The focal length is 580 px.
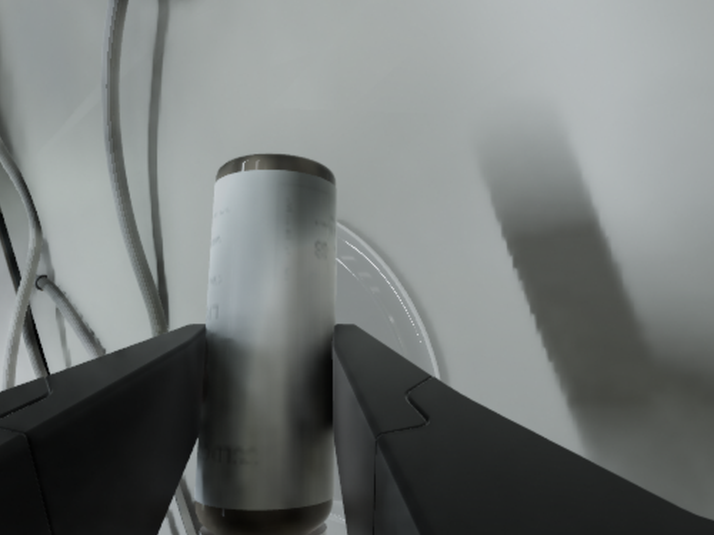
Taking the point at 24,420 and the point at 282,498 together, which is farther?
the point at 282,498

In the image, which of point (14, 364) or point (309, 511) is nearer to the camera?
point (309, 511)

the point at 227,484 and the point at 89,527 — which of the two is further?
the point at 227,484

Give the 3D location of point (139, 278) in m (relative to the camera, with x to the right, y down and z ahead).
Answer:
(-0.104, 0.005, 0.273)

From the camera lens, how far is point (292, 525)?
93mm

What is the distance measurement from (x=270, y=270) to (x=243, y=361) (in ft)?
0.051

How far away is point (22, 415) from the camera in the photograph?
59 millimetres

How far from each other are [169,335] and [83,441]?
0.108 ft

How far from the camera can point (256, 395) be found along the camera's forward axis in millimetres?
94

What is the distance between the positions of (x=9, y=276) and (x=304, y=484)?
424 millimetres

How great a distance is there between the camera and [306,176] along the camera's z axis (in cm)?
10.3

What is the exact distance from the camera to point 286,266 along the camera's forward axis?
98mm

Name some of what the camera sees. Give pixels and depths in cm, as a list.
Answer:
- small bottle (283,251): 9.9 cm
- light grey cable (116,19): 22.2 cm

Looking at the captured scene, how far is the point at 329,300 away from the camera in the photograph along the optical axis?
104 mm

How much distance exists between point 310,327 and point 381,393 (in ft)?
0.112

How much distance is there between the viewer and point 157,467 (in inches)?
3.28

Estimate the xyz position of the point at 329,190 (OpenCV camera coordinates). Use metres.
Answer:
(-0.005, -0.015, 0.107)

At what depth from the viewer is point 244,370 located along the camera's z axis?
0.095 meters
